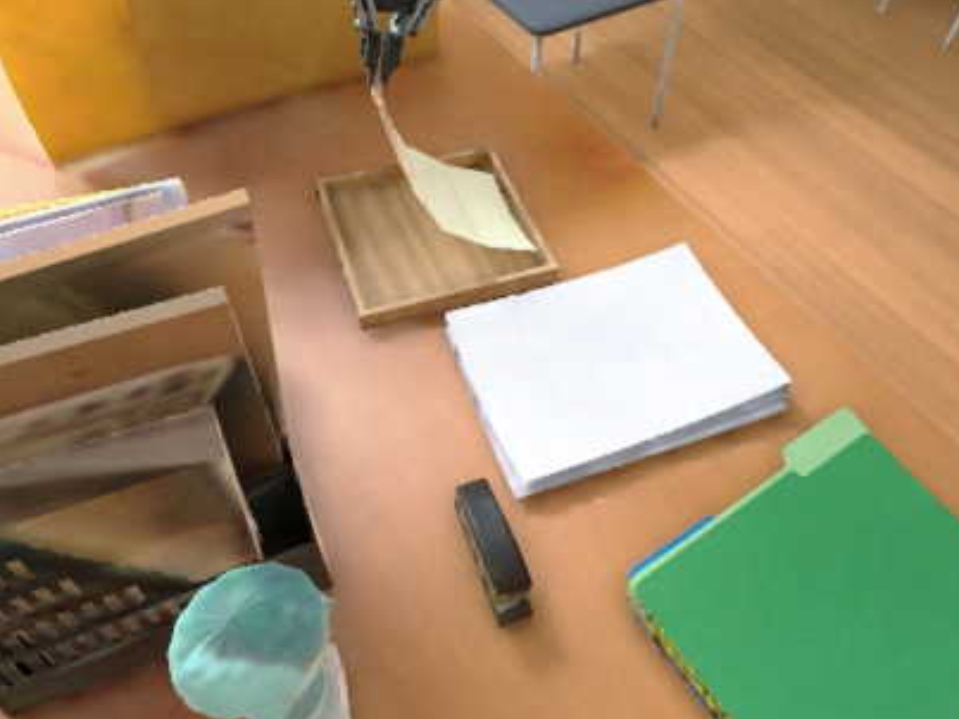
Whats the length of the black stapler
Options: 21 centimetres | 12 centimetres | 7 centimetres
12 centimetres
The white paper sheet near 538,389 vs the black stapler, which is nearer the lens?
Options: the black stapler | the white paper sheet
the black stapler
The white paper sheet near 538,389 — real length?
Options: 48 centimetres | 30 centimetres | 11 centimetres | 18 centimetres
30 centimetres
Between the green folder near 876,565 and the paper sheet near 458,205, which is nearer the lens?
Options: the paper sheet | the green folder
the green folder
